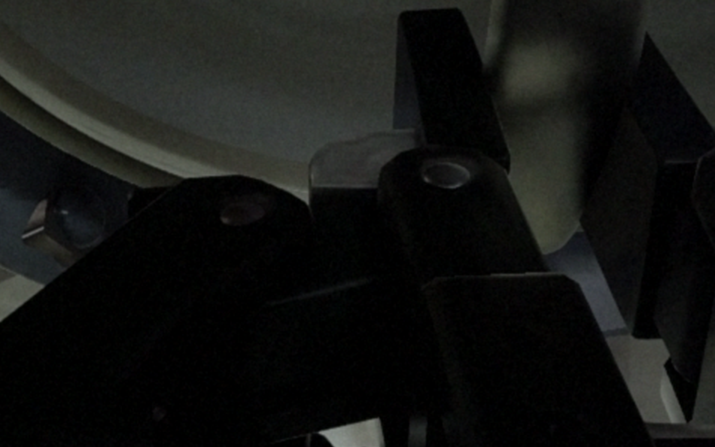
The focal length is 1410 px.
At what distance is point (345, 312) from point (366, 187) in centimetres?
1.7

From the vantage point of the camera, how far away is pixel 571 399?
0.092m

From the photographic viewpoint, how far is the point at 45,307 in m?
0.106

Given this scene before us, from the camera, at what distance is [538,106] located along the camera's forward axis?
0.146 m

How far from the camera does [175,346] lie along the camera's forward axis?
0.351ft

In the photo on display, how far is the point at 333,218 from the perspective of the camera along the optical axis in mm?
128

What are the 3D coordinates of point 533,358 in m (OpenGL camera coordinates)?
(0.012, -0.009, -0.096)

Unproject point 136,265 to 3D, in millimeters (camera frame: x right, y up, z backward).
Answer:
(-17, -3, -111)

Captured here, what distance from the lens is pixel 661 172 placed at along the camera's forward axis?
136mm

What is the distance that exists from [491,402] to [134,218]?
39 millimetres

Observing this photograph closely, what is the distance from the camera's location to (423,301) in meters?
0.103

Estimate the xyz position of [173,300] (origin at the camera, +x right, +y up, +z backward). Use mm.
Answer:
(-14, -6, -107)

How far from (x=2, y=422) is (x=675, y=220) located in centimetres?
7.0

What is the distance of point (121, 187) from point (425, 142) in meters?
0.126

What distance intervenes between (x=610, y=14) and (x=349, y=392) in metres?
0.045

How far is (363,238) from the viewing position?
0.126 m

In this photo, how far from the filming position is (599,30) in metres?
0.139

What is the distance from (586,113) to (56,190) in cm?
12.5
